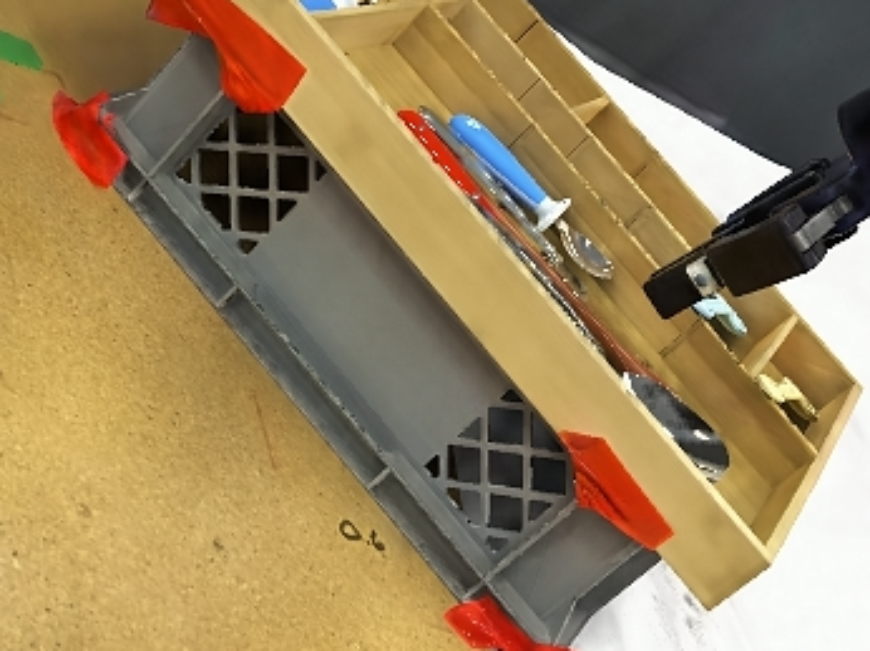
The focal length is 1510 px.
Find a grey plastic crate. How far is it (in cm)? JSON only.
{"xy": [345, 353], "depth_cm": 81.6}
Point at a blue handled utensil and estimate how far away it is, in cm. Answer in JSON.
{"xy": [486, 154], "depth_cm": 86.8}
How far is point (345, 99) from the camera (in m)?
0.762
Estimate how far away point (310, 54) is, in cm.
76.4
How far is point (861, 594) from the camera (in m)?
1.130
